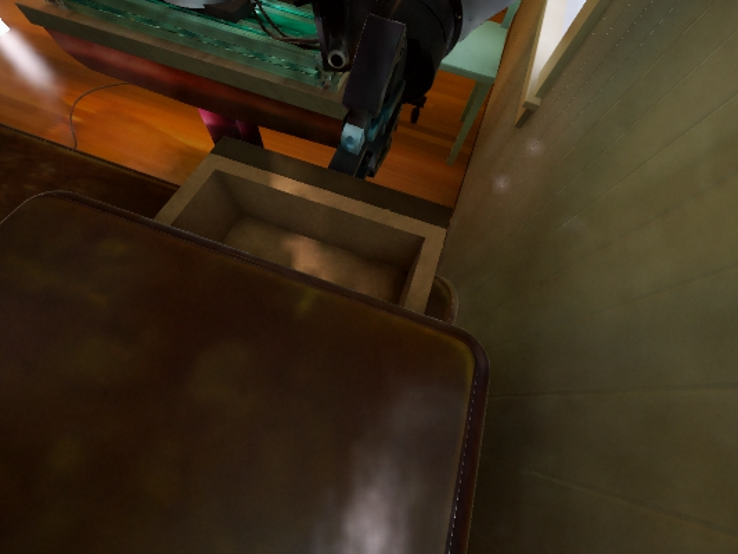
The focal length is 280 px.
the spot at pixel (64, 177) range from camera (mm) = 274
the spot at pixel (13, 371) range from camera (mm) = 100
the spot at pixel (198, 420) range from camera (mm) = 101
